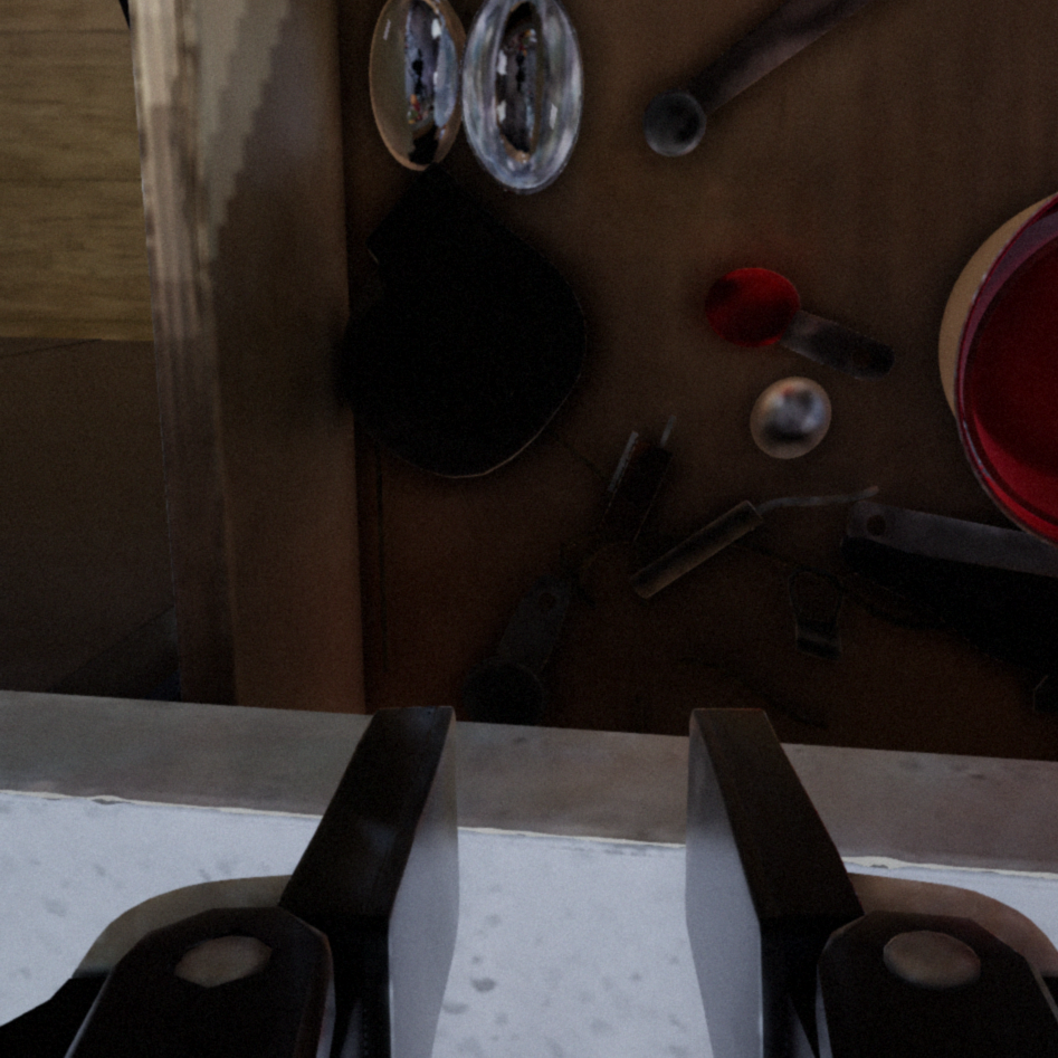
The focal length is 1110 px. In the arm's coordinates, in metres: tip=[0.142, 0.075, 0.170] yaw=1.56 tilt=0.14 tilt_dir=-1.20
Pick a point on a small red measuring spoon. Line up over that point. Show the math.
Small red measuring spoon: pixel (764, 306)
Spot straight below the gripper: (672, 429)
Gap right in the picture ≈ 0.024 m
Gap up in the picture ≈ 0.033 m
Picture right, in the arm's axes = (cos(yaw), sin(yaw)) = (cos(1.56), sin(1.56)) = (0.011, 1.000)
Picture up, in the arm's axes = (-sin(yaw), cos(yaw)) = (-1.000, 0.011)
Move = gap right × picture right + gap up × picture up = 0.024 × (0.011, 1.000) + 0.033 × (-1.000, 0.011) = (-0.033, 0.024) m
Goal = tip + move = (0.142, 0.075) + (-0.033, 0.024) = (0.109, 0.099) m
Distance to move = √((-0.033)² + 0.024²) = 0.041 m
Lined up before the move (within 0.02 m)? 0.041 ≥ 0.02, so no
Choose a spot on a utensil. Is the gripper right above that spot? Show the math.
Utensil: pixel (961, 540)
Spot straight below the gripper: (672, 429)
Gap right in the picture ≈ 0.076 m
Gap up in the picture ≈ -0.026 m
Picture right, in the arm's axes = (cos(yaw), sin(yaw)) = (cos(1.56), sin(1.56)) = (0.011, 1.000)
Picture up, in the arm's axes = (-sin(yaw), cos(yaw)) = (-1.000, 0.011)
Move = gap right × picture right + gap up × picture up = 0.076 × (0.011, 1.000) + (-0.026) × (-1.000, 0.011) = (0.027, 0.076) m
Goal = tip + move = (0.142, 0.075) + (0.027, 0.076) = (0.169, 0.151) m
Distance to move = √(0.027² + 0.076²) = 0.081 m
Lined up (within 0.02 m)? 0.081 ≥ 0.02, so no
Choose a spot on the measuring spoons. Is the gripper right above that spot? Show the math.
Measuring spoons: pixel (507, 57)
Spot straight below the gripper: (672, 429)
Gap right in the picture ≈ -0.043 m
Gap up in the picture ≈ 0.096 m
Picture right, in the arm's axes = (cos(yaw), sin(yaw)) = (cos(1.56), sin(1.56)) = (0.011, 1.000)
Picture up, in the arm's axes = (-sin(yaw), cos(yaw)) = (-1.000, 0.011)
Move = gap right × picture right + gap up × picture up = -0.043 × (0.011, 1.000) + 0.096 × (-1.000, 0.011) = (-0.096, -0.042) m
Goal = tip + move = (0.142, 0.075) + (-0.096, -0.042) = (0.046, 0.033) m
Distance to move = √((-0.096)² + (-0.042)²) = 0.105 m
Lined up (within 0.02 m)? 0.105 ≥ 0.02, so no
